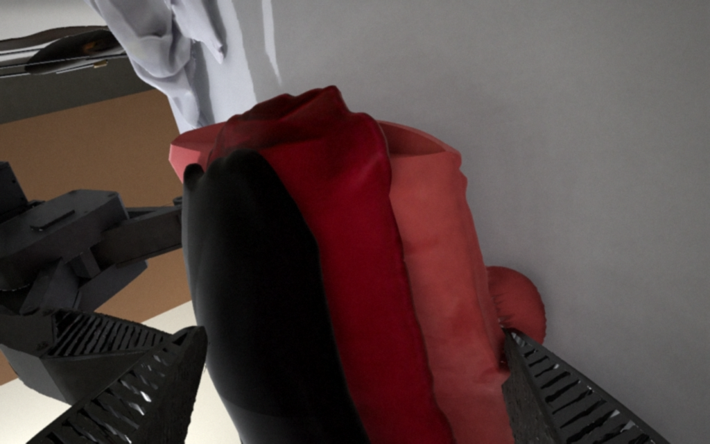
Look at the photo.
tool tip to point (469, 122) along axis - 2 cm
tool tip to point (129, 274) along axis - 10 cm
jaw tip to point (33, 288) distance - 17 cm
